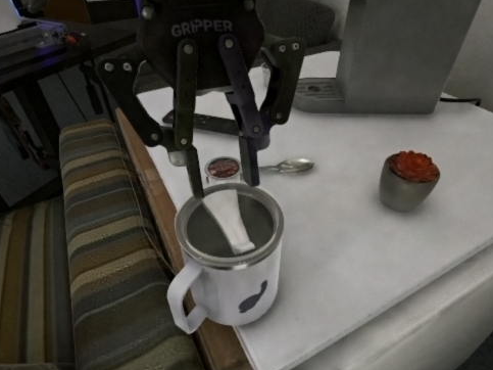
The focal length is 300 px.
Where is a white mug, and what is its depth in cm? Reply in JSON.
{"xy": [232, 290], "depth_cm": 24.0}
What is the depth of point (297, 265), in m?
0.331
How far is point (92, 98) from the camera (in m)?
0.886
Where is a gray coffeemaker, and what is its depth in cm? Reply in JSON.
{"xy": [408, 52], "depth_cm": 49.4}
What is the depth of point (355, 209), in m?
0.392
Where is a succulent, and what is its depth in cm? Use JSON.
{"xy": [407, 177], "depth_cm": 35.7}
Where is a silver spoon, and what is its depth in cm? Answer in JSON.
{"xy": [283, 167], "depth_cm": 45.7}
